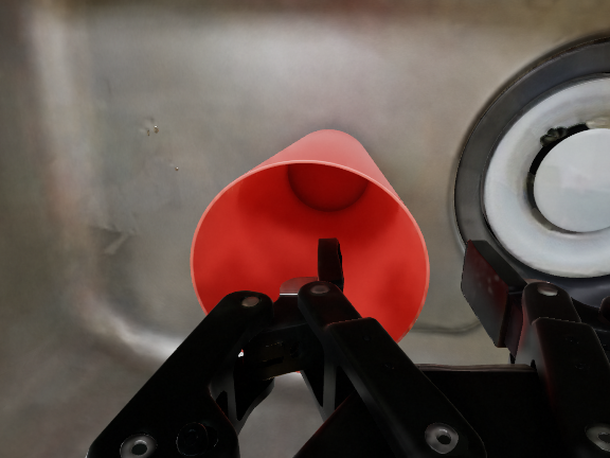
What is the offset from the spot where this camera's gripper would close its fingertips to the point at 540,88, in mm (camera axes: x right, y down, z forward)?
(116, -102, 115)

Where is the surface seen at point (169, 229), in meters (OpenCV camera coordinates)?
(-0.103, 0.000, 0.341)

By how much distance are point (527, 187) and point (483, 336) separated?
0.118m

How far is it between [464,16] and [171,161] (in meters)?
0.214

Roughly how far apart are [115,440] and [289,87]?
9.92 inches

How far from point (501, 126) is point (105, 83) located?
0.889ft

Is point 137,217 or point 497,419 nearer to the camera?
point 497,419

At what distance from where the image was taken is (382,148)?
0.299 meters

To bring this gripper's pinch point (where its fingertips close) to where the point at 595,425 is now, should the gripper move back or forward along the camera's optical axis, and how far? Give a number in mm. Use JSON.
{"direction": "back", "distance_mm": 97}

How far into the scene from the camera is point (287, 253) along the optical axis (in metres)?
0.252

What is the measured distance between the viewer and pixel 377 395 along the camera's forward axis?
0.078 meters

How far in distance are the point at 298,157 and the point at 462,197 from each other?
196mm

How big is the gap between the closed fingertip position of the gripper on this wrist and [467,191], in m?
0.169

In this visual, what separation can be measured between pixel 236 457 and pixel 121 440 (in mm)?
19

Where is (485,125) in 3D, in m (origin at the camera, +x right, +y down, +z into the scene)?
(0.120, -0.069, 0.293)

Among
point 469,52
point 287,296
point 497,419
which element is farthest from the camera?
point 469,52

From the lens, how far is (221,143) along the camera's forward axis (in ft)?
1.018

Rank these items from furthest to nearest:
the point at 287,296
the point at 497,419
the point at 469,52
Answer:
the point at 469,52
the point at 287,296
the point at 497,419

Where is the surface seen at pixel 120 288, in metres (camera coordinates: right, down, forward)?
(-0.151, 0.049, 0.363)

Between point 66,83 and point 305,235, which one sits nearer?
point 305,235

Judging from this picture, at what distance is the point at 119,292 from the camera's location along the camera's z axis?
1.193 feet

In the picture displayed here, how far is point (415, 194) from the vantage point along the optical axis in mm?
308

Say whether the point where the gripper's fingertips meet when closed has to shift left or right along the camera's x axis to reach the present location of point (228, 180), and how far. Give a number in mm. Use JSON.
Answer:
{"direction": "left", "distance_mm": 91}

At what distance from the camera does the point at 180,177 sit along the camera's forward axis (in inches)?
12.75

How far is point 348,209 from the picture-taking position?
0.306 metres

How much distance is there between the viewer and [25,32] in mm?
281

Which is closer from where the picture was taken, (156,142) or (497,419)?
(497,419)
